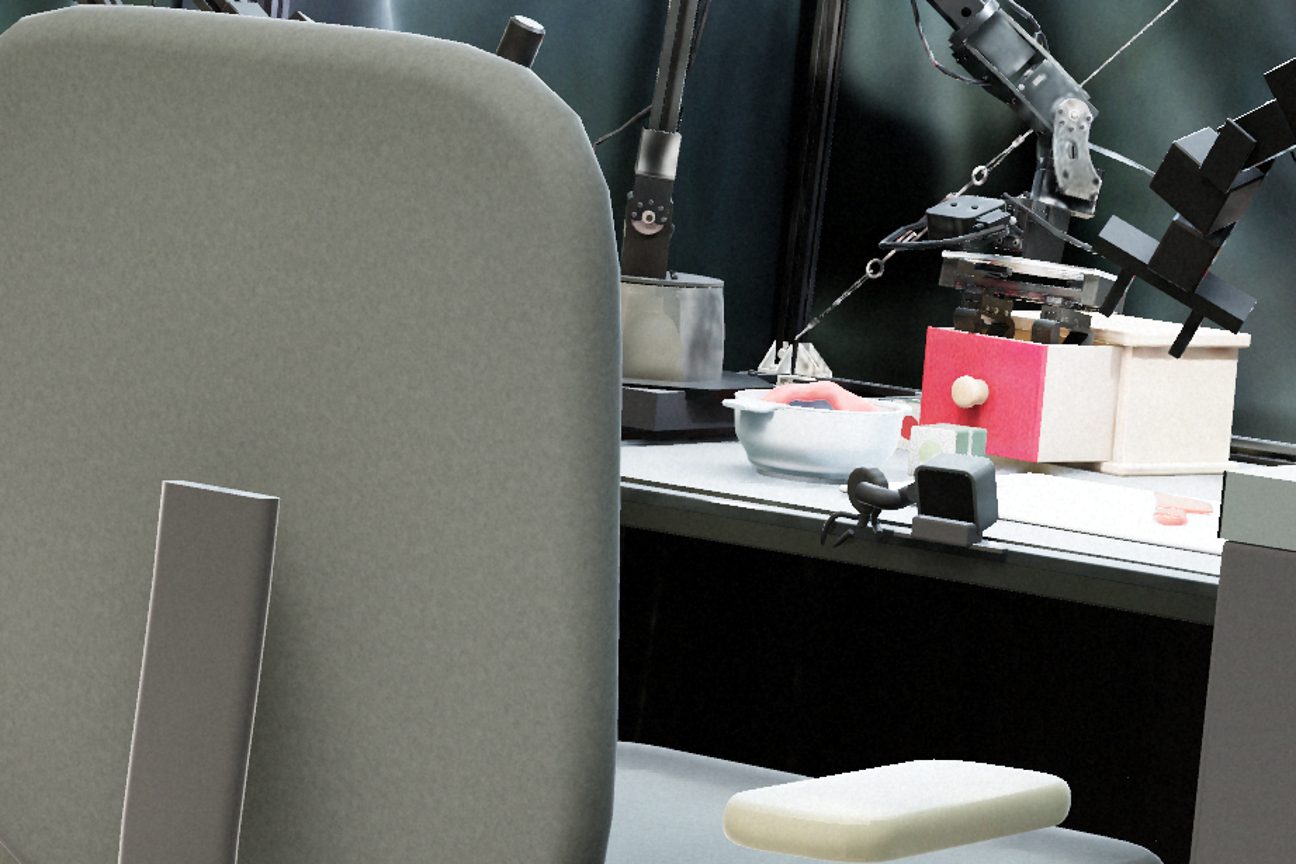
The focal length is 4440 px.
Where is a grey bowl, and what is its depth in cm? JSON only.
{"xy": [827, 451], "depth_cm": 305.0}
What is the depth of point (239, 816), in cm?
228.6
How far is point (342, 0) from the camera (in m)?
3.212
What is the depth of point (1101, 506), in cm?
303.5
